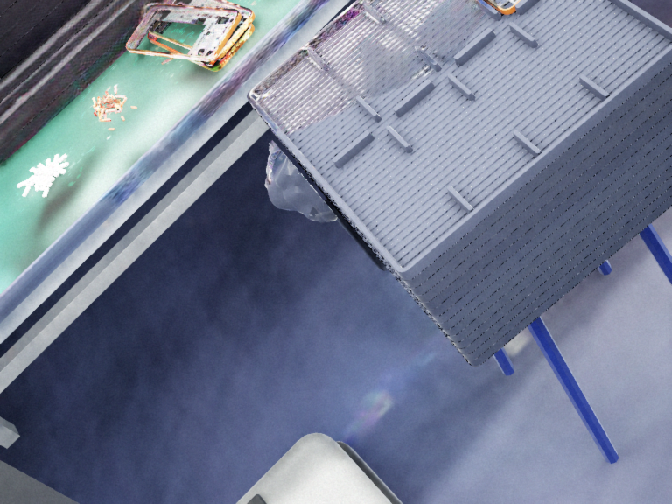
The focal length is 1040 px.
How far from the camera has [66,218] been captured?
1274 mm

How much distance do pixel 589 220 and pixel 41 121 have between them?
29.03 inches

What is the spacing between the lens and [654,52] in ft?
3.432

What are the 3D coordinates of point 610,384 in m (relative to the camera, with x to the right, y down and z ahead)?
(0.439, 0.212, 1.661)

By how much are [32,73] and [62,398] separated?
1042 millimetres

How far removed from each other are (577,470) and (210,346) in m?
0.816

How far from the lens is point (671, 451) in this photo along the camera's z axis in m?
1.558

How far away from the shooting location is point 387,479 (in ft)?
5.766

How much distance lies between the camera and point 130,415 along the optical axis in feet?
6.923

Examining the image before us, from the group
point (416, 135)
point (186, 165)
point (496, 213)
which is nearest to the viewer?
point (496, 213)

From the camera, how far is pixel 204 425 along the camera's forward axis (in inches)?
78.96

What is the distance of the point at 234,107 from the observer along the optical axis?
2.465 meters

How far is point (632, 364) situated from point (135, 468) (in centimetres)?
97.2

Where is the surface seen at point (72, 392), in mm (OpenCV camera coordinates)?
(-565, 301, 2225)

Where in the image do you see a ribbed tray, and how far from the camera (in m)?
[490, 312], 1.144 m

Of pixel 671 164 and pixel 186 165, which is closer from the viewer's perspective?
pixel 671 164

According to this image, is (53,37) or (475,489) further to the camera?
(475,489)

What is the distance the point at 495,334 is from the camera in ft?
3.856
